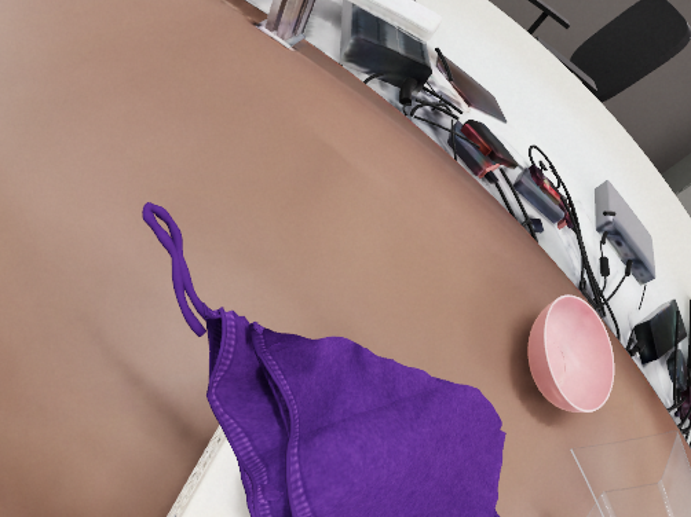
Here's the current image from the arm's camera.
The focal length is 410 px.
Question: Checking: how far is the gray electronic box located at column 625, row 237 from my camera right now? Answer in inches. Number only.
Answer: 23.8

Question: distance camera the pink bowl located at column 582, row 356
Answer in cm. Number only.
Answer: 44.4

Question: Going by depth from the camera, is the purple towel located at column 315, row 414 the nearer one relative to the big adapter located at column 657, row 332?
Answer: yes

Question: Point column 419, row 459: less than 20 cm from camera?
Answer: yes

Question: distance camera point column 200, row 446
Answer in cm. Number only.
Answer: 27.6

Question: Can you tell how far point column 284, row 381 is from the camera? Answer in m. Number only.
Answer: 0.157

